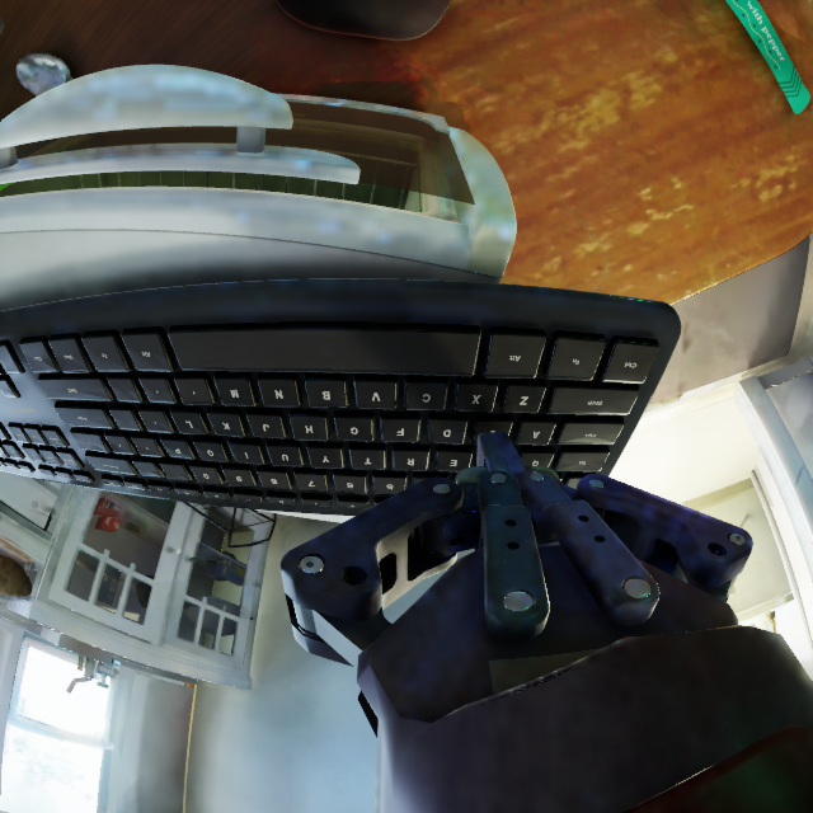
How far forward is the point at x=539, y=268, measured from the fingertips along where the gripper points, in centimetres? About 22.8 centimetres along the axis.
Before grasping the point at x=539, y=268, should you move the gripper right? Yes.
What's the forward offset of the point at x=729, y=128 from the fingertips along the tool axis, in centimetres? 14.3 centimetres from the fingertips.
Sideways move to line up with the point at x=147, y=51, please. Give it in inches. Roughly 9.4 inches to the left for the point at x=147, y=51.
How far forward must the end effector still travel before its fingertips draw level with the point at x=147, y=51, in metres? The point at x=147, y=51: 0.116 metres.
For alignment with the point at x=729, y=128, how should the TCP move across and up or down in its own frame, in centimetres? To line the gripper up with the point at x=729, y=128 in its own frame, it should move 24.4 centimetres to the right and 22.8 centimetres up.
